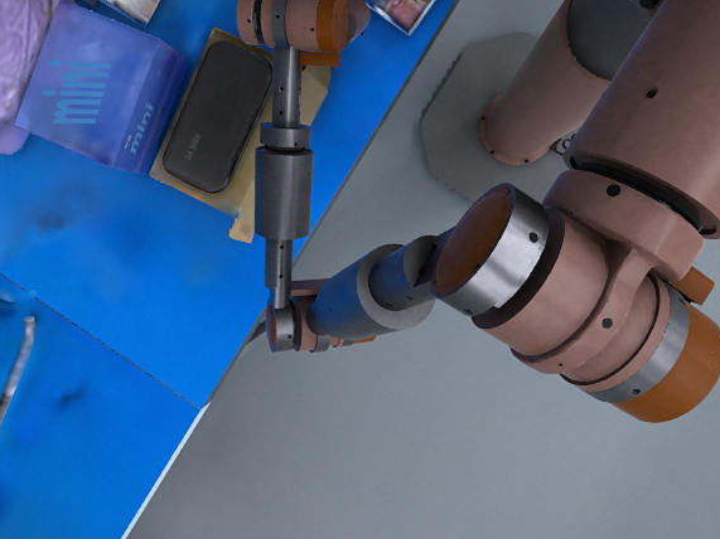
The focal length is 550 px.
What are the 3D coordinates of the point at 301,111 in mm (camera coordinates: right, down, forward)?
(-86, -234, 796)

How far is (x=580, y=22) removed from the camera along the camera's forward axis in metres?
0.698

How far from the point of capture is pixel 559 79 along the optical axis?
0.831 m

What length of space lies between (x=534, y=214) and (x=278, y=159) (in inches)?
12.40

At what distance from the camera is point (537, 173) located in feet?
5.033

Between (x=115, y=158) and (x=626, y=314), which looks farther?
(x=115, y=158)

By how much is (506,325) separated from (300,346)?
36.6 centimetres

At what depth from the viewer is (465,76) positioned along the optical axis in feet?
5.027

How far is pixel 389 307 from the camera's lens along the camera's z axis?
403 millimetres

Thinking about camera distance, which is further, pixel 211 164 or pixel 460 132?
pixel 460 132

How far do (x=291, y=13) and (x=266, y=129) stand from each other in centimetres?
10.8

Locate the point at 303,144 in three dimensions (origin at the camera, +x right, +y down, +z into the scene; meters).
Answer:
(-0.057, -0.125, 0.537)

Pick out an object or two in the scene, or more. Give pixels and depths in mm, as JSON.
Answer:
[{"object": "black zipped tool case", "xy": [246, 88], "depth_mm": 766}, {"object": "blue box", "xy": [120, 122], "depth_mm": 765}]

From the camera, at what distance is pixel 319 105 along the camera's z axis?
2.646 feet

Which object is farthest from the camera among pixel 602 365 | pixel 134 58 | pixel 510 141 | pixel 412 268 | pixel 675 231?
pixel 510 141

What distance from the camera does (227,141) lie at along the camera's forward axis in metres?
0.776

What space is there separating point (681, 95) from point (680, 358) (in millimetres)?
133

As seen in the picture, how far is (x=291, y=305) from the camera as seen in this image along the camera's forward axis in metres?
0.621
